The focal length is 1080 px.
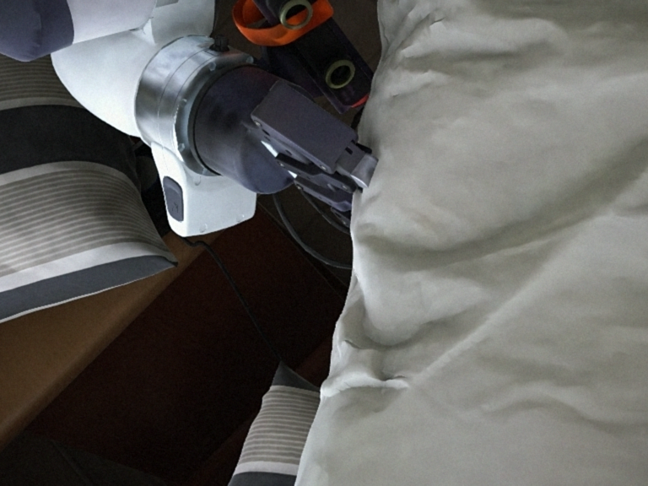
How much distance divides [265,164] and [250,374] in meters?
0.82

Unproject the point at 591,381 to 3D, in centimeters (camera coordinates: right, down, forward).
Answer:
(12.3, 6.4, 49.3)

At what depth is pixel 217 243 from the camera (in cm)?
121.0

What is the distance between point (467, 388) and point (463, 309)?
4.4 cm

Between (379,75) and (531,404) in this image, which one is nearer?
(531,404)

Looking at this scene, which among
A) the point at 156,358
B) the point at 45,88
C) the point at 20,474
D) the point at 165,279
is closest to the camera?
the point at 45,88

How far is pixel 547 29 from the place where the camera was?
59.0 centimetres

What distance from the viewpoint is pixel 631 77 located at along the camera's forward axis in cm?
55.0

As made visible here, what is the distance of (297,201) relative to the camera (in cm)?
180.1

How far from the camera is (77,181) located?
94.6 cm

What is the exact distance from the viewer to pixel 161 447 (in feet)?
4.74

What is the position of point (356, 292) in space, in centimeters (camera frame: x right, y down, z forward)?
(1.8, 2.8, 60.4)

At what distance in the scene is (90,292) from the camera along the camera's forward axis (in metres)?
0.97

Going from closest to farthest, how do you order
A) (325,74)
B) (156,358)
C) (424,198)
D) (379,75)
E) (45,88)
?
1. (424,198)
2. (379,75)
3. (325,74)
4. (45,88)
5. (156,358)

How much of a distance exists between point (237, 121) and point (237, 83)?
32mm

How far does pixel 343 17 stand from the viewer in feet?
6.25

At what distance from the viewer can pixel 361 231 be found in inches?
23.62

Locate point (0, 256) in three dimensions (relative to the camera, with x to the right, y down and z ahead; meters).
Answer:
(-0.274, 0.012, 0.927)

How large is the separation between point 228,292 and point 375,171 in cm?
70.4

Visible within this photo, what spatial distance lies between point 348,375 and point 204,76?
260 millimetres

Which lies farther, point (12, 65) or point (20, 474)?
point (20, 474)

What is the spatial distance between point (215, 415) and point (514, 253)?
1015 millimetres

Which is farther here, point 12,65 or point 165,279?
point 165,279
